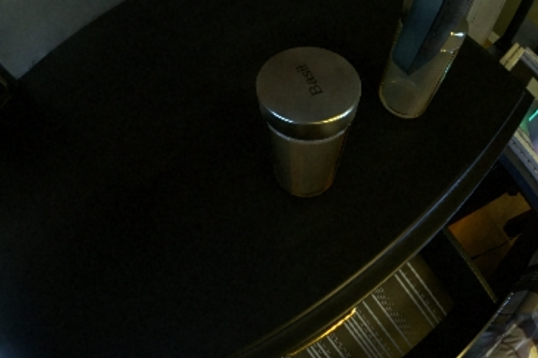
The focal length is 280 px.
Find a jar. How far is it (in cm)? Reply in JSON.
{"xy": [313, 165], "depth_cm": 13.3}
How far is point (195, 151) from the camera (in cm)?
20.9
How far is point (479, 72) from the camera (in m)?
0.21
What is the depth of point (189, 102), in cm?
23.1
